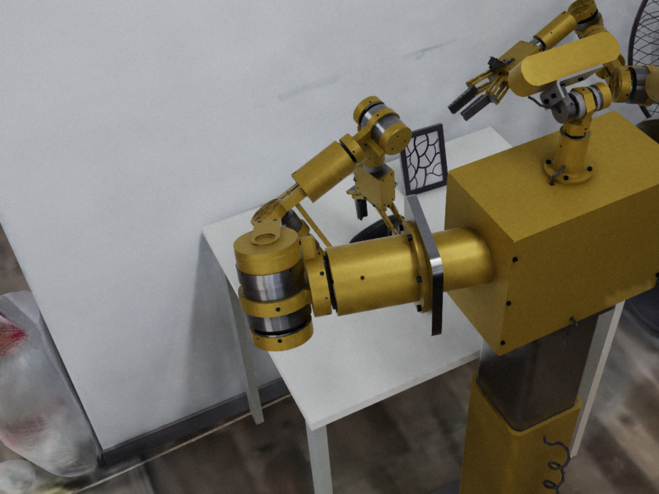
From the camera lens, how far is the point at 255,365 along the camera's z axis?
2361 millimetres

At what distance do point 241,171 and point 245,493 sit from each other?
938mm

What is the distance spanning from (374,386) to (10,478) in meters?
1.229

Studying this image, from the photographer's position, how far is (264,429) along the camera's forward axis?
2.405m

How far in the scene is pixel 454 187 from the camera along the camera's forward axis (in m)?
1.201

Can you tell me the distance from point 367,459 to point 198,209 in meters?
0.907

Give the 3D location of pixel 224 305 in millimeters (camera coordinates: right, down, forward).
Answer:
(-277, 155, 2145)

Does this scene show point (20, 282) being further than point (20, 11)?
Yes

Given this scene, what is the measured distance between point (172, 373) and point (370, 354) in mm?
785

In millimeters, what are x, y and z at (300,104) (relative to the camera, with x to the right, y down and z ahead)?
(-65, -321, 1839)

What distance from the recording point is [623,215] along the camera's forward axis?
1.170 meters

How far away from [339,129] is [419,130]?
19.0 cm

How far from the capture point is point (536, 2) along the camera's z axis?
1.957 m

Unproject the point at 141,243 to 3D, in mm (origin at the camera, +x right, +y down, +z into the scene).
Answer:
(-436, -8, 1889)

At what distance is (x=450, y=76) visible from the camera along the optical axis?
1985 mm

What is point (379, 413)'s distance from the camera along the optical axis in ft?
7.955

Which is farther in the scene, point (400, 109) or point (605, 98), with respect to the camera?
point (400, 109)

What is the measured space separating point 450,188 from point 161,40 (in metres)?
0.707

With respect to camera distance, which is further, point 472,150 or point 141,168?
point 472,150

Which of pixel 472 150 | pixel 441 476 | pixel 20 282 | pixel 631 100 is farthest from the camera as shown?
pixel 20 282

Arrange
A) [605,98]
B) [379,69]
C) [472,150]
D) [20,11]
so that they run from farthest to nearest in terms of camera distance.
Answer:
[472,150], [379,69], [20,11], [605,98]

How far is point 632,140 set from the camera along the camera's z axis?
48.46 inches

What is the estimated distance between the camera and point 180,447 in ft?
7.803
